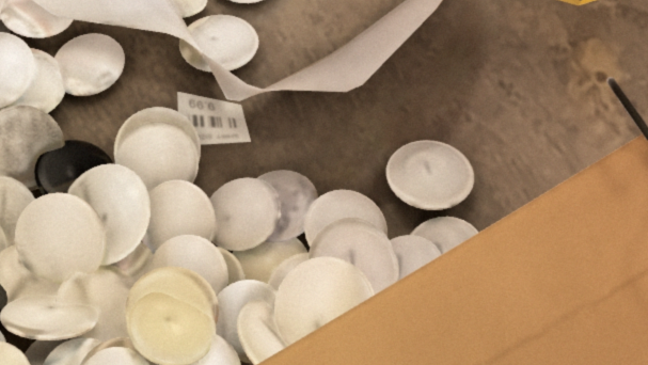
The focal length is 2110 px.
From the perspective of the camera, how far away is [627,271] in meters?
0.815

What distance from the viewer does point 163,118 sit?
1064mm

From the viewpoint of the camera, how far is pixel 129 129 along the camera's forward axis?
106.5cm

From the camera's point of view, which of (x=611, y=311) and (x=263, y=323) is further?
(x=263, y=323)

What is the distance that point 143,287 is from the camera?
100.5 centimetres

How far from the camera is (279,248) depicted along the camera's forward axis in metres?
1.036

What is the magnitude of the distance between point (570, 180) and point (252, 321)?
0.718ft

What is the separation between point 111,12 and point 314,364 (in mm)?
306

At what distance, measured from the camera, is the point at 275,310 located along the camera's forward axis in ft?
3.286

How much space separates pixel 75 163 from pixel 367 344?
0.293 m

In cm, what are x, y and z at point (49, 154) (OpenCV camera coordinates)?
(-13.7, -1.4, 105.8)

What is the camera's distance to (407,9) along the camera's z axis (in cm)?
107.7

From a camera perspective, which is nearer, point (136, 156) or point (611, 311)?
point (611, 311)

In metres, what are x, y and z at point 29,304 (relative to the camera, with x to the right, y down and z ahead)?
(-0.142, 0.059, 1.018)

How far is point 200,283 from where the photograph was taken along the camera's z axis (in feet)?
3.306

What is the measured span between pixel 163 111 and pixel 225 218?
0.221ft

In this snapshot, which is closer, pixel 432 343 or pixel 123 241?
pixel 432 343
